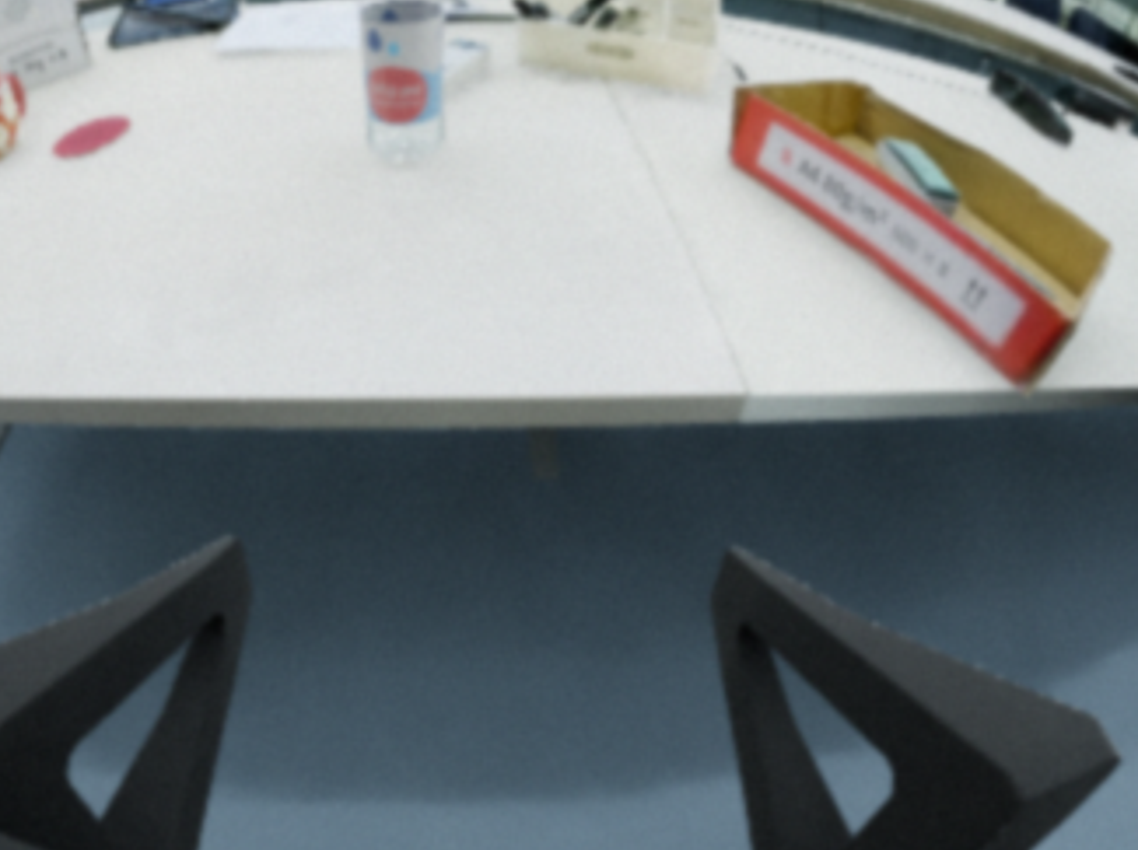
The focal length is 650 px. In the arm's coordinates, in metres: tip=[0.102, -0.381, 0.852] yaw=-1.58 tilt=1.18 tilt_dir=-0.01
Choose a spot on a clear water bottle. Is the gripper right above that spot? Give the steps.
Clear water bottle: at (407, 124)
Going straight down, the gripper lands at: (463, 828)
Error right in the image ≈ -0.061 m
Error up in the image ≈ 0.421 m
Image right, in the arm's axes = (cos(yaw), sin(yaw)) = (cos(-1.58), sin(-1.58)) = (-0.009, -1.000)
Image up, in the arm's axes = (-sin(yaw), cos(yaw)) = (1.000, -0.009)
Move = error right * image right + error up * image up = -0.061 * (-0.009, -1.000) + 0.421 * (1.000, -0.009) = (0.422, 0.057) m
New position = tip + move = (0.102, -0.381) + (0.422, 0.057) = (0.524, -0.324) m
Distance to move = sqrt(0.422^2 + 0.057^2) = 0.426 m
Lined up (within 0.02 m)? 0.426 >= 0.02, so no
